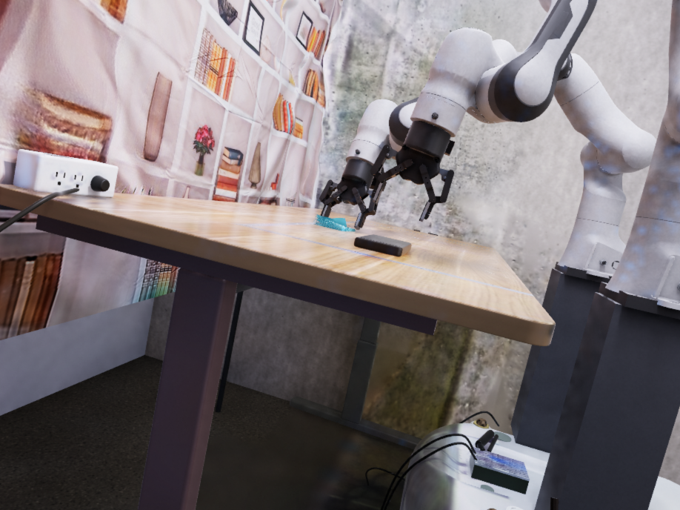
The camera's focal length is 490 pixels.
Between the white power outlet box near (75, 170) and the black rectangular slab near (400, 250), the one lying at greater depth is the black rectangular slab.
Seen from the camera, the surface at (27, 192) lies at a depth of 65 cm.
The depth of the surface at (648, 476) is 84 cm.
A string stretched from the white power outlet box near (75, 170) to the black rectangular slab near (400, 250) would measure 50 cm.
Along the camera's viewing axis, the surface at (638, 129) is 123 cm out.
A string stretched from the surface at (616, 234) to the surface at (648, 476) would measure 67 cm.
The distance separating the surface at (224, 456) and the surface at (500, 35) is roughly 183 cm.
